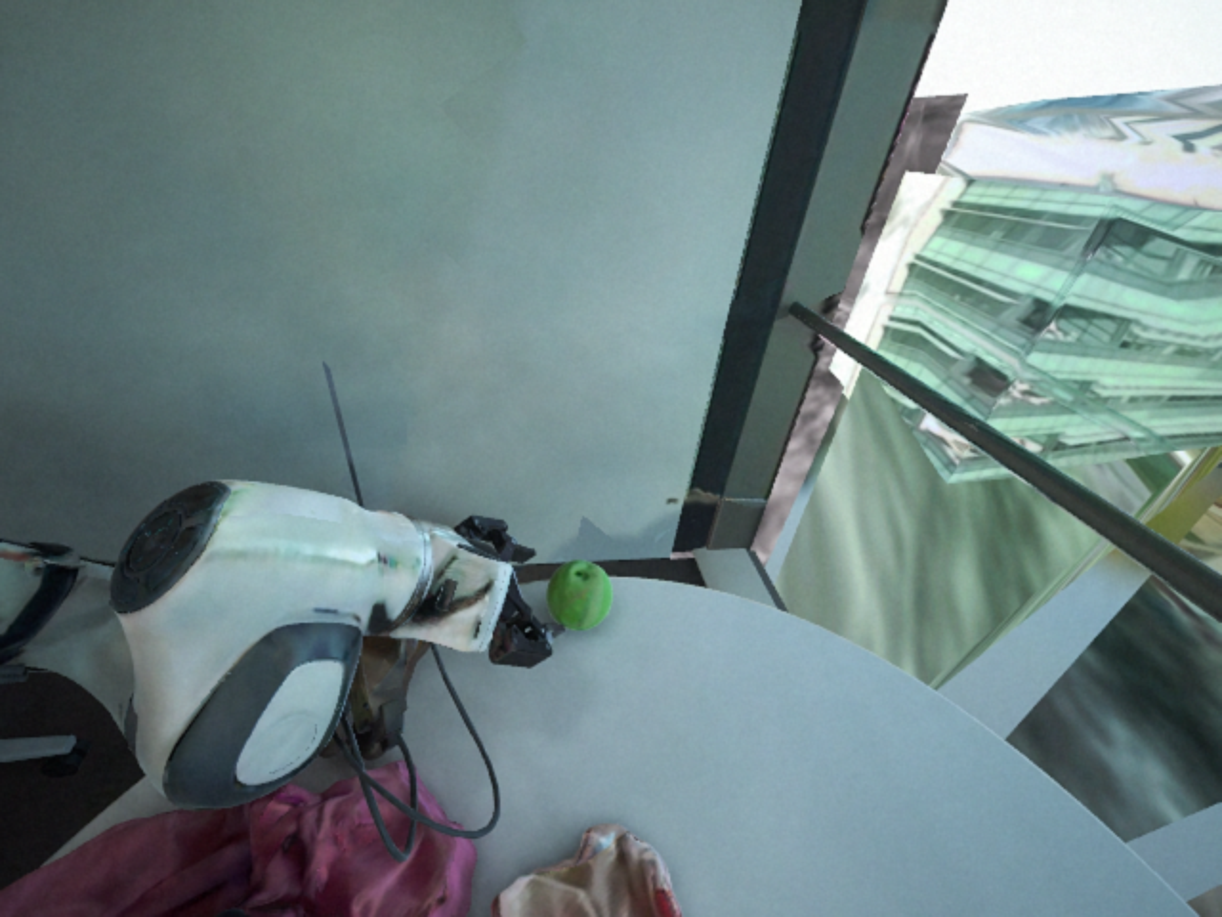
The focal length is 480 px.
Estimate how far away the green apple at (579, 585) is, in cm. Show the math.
Physical span: about 7.9 cm
Edge pixels: (579, 560), (579, 629)
Apparent span = 629 - 560 = 69 px
Depth = focal length * physical span / apparent span = 480 * 7.9 / 69 = 55.0 cm
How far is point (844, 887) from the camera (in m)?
0.405
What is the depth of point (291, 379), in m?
1.156
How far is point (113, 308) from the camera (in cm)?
101.3
